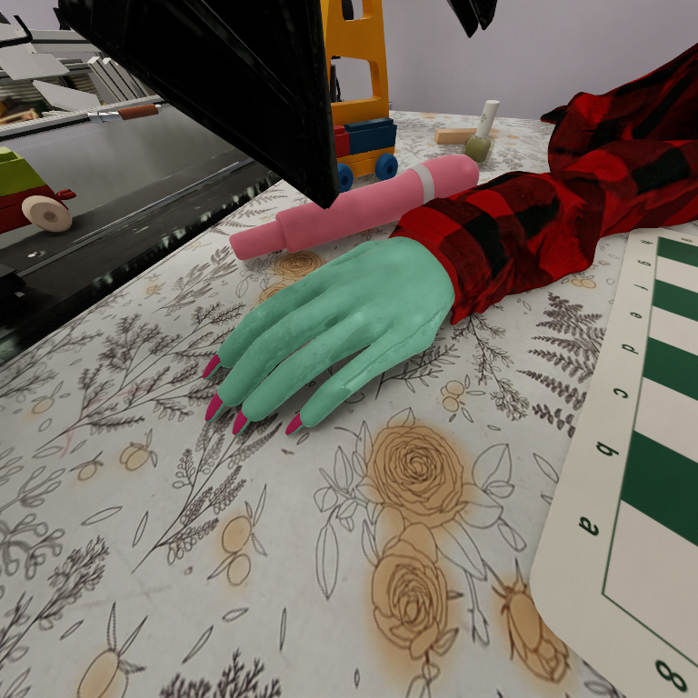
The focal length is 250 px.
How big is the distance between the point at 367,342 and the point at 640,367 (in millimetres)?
156

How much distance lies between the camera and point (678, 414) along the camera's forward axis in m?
0.122

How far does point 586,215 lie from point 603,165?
0.210ft

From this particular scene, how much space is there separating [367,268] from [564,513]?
0.463 ft

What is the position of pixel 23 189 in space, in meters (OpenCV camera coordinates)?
(-0.278, -0.136, 0.209)

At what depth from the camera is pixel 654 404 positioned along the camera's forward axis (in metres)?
0.125

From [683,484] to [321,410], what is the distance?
157 mm

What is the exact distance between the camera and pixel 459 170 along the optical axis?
0.727 feet

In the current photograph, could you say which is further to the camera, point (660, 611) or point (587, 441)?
point (587, 441)

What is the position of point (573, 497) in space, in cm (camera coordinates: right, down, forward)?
(9.2, 6.1, 10.1)

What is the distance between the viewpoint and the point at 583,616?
81mm

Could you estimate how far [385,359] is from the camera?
0.120 metres

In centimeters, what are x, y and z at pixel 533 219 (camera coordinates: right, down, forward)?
(12.1, -8.5, 16.1)

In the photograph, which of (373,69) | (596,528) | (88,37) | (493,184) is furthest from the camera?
(373,69)

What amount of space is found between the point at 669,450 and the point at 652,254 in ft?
0.618

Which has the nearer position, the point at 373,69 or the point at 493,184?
the point at 493,184

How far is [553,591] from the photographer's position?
0.277 feet

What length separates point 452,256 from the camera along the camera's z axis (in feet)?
0.437

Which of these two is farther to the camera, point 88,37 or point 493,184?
point 493,184

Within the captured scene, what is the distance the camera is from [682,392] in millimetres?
129

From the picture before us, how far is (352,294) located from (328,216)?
0.108m

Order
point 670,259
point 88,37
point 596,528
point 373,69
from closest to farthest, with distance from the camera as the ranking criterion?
point 88,37 → point 596,528 → point 670,259 → point 373,69

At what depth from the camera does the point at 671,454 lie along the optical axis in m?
0.110
